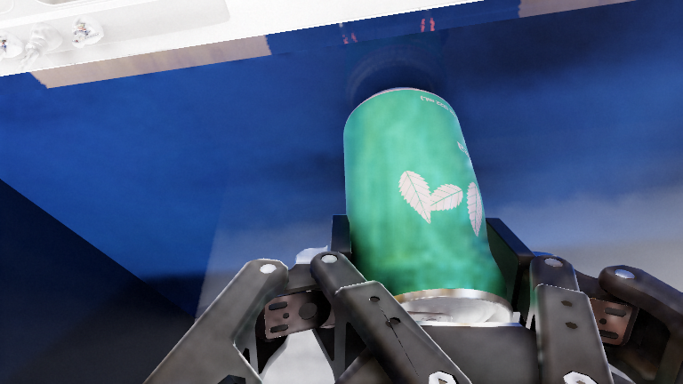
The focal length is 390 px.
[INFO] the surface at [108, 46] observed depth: 89.9 cm
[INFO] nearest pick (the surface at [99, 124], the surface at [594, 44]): the surface at [594, 44]
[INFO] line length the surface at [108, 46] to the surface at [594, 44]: 100.8 cm
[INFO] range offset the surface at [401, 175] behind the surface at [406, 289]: 2.3 cm
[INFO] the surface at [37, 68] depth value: 94.7 cm
